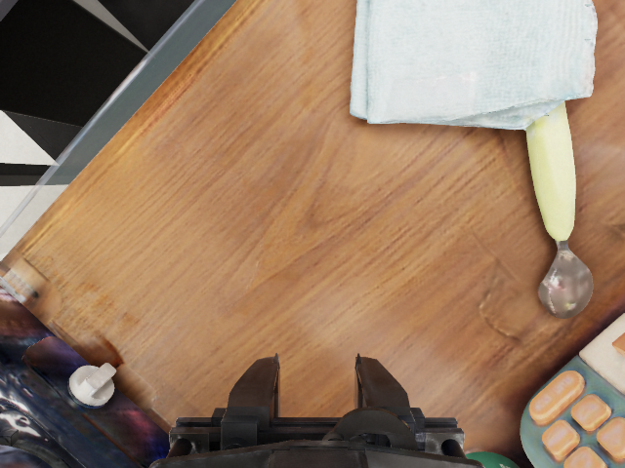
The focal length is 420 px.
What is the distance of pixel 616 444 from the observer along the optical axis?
0.201 metres

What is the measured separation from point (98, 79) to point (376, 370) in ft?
2.151

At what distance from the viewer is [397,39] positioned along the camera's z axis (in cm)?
23.5

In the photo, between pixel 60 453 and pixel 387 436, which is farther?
pixel 60 453

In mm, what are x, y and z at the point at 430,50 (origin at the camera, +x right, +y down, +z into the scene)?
(65, -102, 234)

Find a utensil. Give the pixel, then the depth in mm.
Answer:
(548, 136), 238 mm

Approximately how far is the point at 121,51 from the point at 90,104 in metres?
0.107

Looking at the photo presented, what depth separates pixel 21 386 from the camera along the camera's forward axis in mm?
237

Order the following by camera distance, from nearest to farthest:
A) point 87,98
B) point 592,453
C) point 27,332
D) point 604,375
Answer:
point 592,453
point 604,375
point 27,332
point 87,98

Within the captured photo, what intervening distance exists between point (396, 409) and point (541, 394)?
0.550 feet

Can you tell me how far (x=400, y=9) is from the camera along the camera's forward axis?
235 mm

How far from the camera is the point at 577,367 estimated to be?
0.846 ft

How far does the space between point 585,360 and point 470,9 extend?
0.716ft

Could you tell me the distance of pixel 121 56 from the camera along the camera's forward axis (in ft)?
2.103

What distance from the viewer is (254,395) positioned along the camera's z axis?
15.0 cm

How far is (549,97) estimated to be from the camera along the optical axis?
223mm

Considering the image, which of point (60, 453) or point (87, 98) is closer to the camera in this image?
point (60, 453)

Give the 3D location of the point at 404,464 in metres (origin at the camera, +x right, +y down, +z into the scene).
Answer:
(0.027, 0.068, 0.124)
